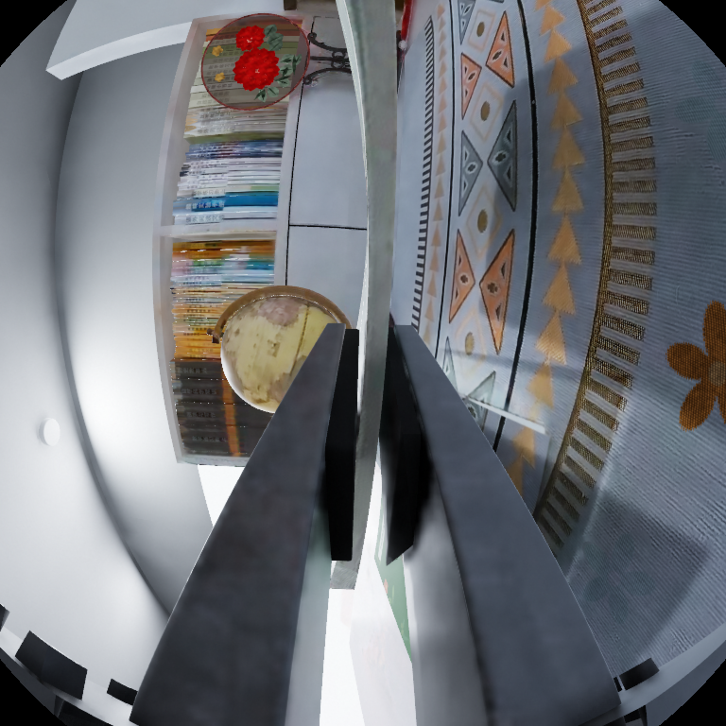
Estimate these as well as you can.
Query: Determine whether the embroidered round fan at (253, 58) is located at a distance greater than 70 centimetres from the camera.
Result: nope
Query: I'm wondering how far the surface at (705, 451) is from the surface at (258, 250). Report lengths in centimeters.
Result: 63.4 centimetres
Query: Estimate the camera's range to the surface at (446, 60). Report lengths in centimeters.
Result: 24.5 centimetres
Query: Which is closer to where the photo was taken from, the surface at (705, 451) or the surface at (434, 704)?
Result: the surface at (434, 704)
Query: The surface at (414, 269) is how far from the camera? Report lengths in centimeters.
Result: 39.6 centimetres
